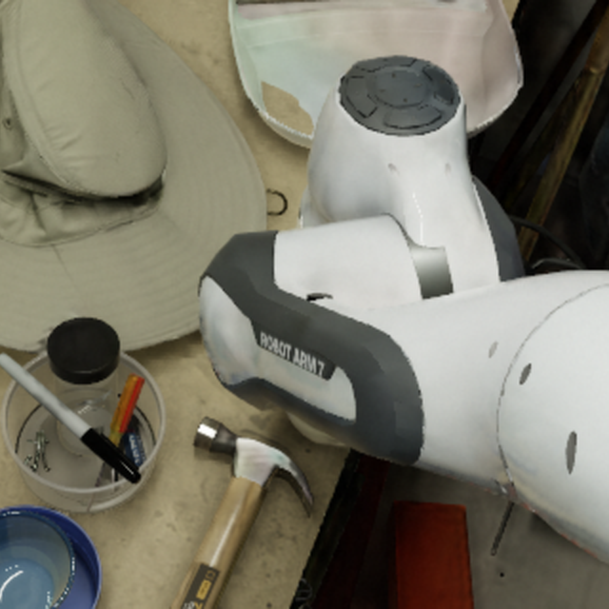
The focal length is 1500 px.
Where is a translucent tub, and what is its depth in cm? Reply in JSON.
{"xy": [94, 501], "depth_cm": 105.5}
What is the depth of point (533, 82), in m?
2.232
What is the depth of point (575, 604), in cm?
204.6
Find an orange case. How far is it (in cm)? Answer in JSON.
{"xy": [444, 569], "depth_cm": 196.8}
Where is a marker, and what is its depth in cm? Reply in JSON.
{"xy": [73, 419], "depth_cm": 103.7}
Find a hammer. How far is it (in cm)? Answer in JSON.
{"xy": [233, 516], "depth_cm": 106.8}
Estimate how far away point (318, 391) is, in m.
0.713
